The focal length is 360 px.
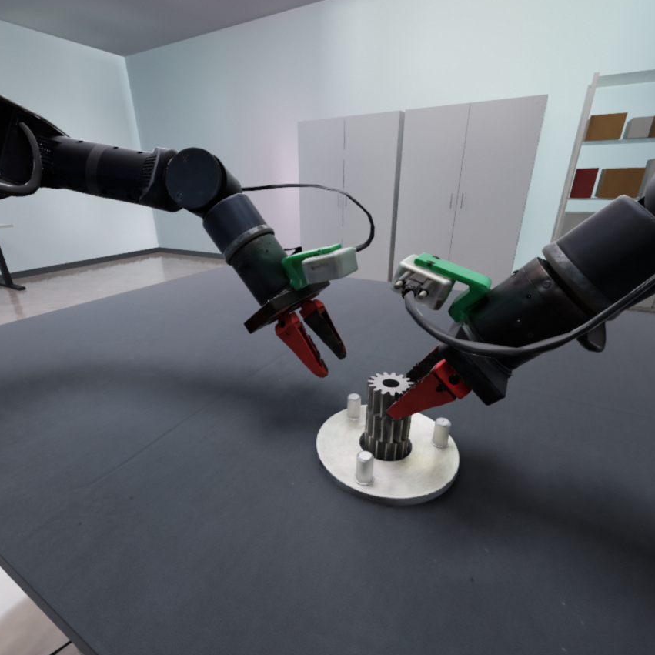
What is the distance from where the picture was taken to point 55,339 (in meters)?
0.612

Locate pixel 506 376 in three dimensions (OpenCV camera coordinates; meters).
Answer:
(0.127, 0.036, 0.260)

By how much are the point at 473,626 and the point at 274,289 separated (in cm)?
30.1

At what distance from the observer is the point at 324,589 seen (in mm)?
230

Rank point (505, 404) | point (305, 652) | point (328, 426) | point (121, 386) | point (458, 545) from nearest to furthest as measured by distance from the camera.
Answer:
point (305, 652), point (458, 545), point (328, 426), point (505, 404), point (121, 386)

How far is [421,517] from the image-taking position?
284 millimetres

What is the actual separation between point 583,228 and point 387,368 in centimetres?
32.3

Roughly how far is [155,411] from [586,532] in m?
0.427

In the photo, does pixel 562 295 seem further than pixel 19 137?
No

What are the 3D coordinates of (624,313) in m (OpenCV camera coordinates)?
(0.590, -0.024, 0.745)

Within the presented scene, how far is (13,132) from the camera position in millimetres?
379

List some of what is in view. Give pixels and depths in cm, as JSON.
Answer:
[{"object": "silver carrier plate", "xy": [380, 485], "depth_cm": 30.4}, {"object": "gear", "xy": [383, 427], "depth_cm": 32.4}]

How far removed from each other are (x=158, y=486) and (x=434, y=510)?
23.8 cm

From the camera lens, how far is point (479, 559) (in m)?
0.253

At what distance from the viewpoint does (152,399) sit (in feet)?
1.431

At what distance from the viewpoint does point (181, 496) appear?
29.8 cm

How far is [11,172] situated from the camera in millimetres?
379

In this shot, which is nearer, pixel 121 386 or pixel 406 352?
pixel 121 386
